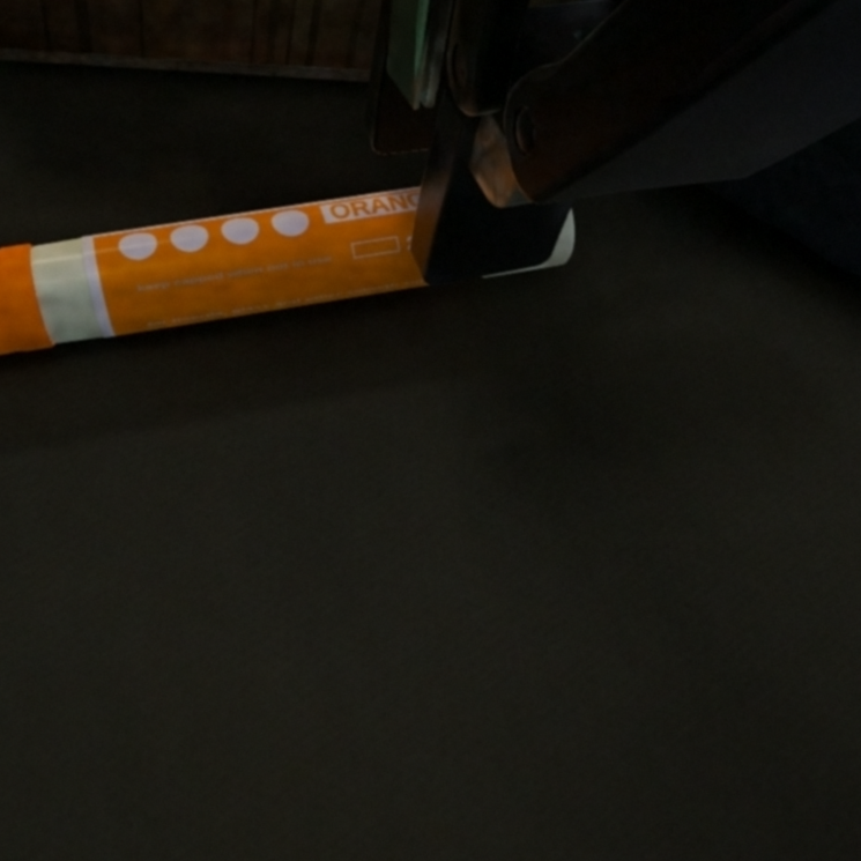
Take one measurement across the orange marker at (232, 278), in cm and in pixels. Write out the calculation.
Actual size ≈ 1.7 cm
Edges: (224, 216), (238, 315)
Size in the image = √((238 − 224)² + (315 − 216)²) = 100 px
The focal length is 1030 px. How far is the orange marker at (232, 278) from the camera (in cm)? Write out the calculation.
Distance = focal length × actual size ÷ size in the image = 1030 × 1.7 ÷ 100 = 17.5 cm
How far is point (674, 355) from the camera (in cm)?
18.8
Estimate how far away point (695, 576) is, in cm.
16.5
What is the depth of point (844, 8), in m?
0.067
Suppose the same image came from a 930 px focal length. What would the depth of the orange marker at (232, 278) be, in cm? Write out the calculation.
Distance = focal length × actual size ÷ size in the image = 930 × 1.7 ÷ 100 = 15.8 cm
